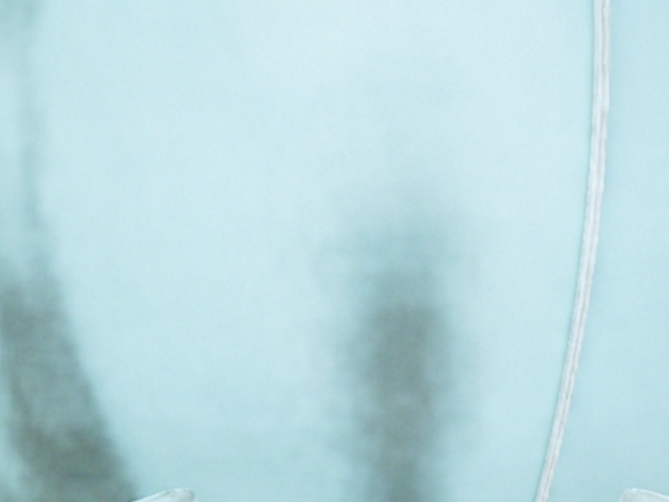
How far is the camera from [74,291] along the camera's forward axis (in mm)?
412

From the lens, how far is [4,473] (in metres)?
0.514

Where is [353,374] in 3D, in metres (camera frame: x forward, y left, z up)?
(0.402, -0.016, -0.105)

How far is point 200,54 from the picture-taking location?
34.1cm

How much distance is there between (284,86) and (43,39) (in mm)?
235

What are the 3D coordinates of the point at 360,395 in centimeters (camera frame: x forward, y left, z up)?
(40.7, -2.1, -12.6)

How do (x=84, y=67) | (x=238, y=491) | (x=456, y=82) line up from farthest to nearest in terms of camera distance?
(x=238, y=491)
(x=84, y=67)
(x=456, y=82)

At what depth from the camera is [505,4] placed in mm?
305

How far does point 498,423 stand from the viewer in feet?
1.319

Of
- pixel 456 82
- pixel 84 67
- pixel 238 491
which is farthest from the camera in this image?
pixel 238 491

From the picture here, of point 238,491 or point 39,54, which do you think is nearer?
point 39,54

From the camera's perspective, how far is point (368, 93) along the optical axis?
0.336 m

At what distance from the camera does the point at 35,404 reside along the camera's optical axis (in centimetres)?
46.3

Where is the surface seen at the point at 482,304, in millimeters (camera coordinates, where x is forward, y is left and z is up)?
(372, -119, -43)

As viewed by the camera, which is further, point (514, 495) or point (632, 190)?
point (514, 495)

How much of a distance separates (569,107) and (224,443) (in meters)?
0.431

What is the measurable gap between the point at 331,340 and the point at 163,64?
0.263 meters

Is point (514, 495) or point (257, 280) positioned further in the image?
point (514, 495)

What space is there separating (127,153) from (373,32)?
8.56 inches

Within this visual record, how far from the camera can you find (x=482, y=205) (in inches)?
13.77

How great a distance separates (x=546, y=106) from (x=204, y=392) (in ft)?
1.256

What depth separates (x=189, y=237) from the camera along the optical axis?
38.3cm

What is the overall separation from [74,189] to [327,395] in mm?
290
